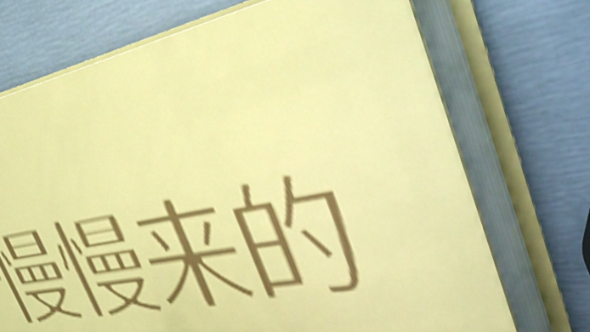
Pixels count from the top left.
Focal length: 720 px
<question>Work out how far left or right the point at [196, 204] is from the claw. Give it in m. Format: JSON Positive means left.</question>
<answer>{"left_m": 0.011}</answer>
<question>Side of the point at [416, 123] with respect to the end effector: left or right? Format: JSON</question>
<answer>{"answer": "right"}</answer>
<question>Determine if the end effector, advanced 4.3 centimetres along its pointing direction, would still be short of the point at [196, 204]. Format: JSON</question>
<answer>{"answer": false}</answer>
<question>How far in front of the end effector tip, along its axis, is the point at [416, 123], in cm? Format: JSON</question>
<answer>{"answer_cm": 0.7}</answer>
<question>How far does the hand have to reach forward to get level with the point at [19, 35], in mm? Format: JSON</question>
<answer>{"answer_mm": 80}</answer>
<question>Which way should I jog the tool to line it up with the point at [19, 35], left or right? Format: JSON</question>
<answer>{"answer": "left"}</answer>
